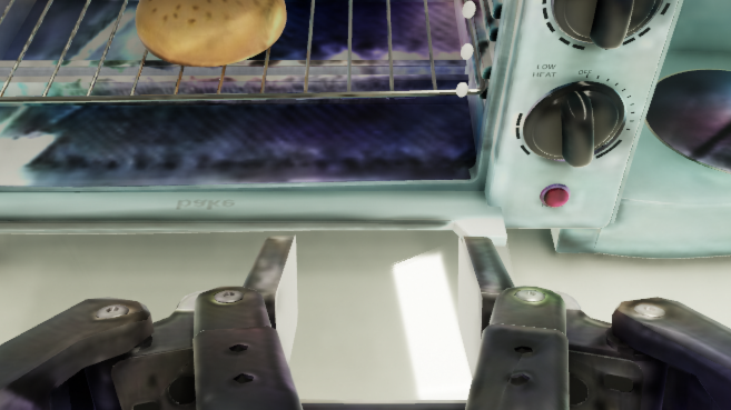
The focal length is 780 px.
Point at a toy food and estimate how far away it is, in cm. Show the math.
Location: (228, 7)
Edge pixels: (135, 14), (285, 14)
Apparent size = 285 - 135 = 150 px
Physical size ≈ 6.4 cm
Depth = focal length · physical size / apparent size = 780 · 6.4 / 150 = 33.3 cm
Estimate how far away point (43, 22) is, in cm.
43.5
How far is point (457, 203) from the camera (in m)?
0.336
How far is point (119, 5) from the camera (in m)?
0.450
